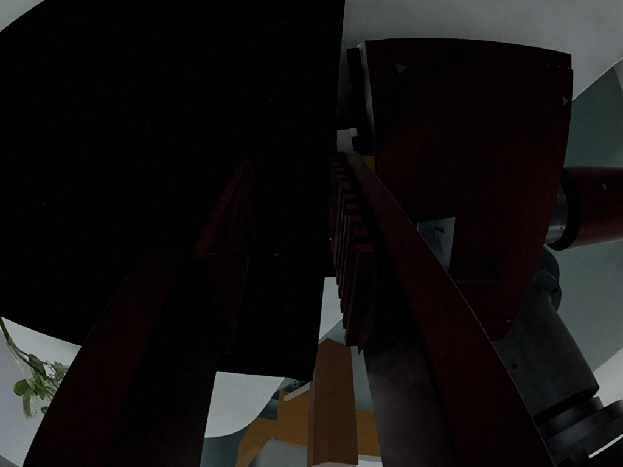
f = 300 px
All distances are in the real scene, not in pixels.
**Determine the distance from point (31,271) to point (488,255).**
Around 21.4cm.

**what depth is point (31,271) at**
Estimated at 9.5cm.

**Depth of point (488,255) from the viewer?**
Maybe 11.7cm.

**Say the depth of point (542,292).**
Maybe 20.4cm.

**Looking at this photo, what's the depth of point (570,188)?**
10.8cm.

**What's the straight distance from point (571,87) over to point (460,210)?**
I'd say 7.1cm.

